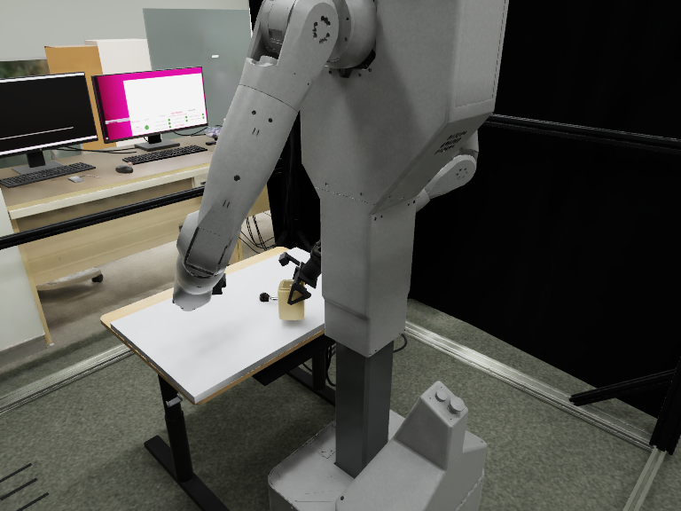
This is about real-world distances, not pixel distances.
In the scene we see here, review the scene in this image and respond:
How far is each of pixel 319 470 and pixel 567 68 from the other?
163.1 cm

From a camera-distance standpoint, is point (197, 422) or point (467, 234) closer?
point (197, 422)

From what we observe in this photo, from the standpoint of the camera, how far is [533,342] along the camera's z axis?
2.41m

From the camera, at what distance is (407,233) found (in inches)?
48.29

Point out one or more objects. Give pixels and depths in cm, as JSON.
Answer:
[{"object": "cream yellow square cup", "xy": [293, 311], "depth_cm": 155.8}]

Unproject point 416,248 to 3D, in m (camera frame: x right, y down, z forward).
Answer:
(0.410, -0.036, 2.715)

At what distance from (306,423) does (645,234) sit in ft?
4.88

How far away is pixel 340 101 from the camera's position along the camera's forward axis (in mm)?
1041

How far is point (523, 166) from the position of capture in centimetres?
208.6

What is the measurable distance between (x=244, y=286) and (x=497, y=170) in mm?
1184

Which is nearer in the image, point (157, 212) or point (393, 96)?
point (393, 96)

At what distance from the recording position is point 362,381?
52.86 inches

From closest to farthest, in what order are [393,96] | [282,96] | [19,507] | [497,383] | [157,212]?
[282,96]
[393,96]
[19,507]
[497,383]
[157,212]

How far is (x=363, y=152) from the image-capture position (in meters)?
1.04

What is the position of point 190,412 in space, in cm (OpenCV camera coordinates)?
(-63.2, 65.8, 211.0)

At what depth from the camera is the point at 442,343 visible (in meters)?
2.49

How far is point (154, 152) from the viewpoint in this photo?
3010 mm

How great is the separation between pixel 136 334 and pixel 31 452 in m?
0.83
